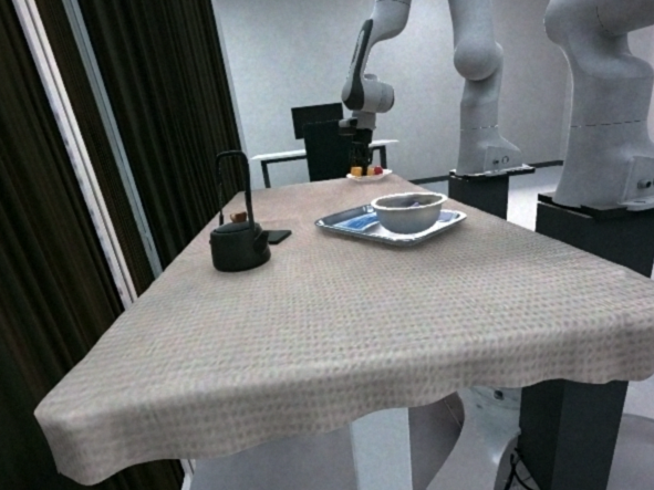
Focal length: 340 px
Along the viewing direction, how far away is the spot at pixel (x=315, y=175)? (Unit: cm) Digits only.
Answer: 237.5
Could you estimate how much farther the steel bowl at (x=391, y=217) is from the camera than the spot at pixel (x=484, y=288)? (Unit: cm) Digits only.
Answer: 19.3
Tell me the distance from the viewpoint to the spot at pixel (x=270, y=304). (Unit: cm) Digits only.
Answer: 41.6
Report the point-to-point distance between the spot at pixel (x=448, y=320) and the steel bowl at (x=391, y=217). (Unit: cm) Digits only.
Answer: 27.5
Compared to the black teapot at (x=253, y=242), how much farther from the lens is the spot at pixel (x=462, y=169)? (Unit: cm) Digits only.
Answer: 56.6
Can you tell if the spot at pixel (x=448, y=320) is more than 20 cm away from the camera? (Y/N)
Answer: Y
